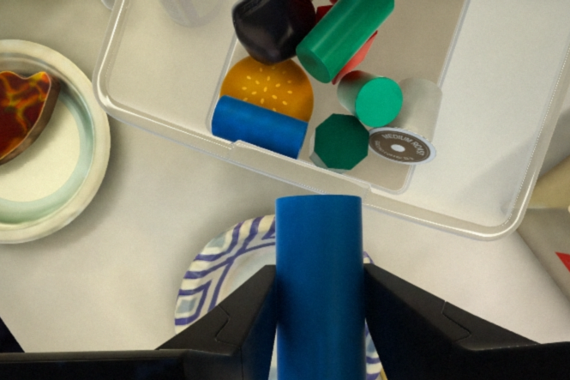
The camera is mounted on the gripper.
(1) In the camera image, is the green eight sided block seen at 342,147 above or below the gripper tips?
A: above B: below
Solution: A: above
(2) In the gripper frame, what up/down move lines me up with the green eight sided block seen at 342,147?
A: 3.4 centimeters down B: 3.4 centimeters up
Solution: B: 3.4 centimeters up
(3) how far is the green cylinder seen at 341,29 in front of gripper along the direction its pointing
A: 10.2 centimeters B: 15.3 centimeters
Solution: A: 10.2 centimeters
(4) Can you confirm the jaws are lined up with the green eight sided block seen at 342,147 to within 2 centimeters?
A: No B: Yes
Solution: A: No
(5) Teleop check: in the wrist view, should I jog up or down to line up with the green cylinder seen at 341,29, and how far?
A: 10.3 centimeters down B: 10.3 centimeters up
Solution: B: 10.3 centimeters up
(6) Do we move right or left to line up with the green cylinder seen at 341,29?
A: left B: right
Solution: B: right
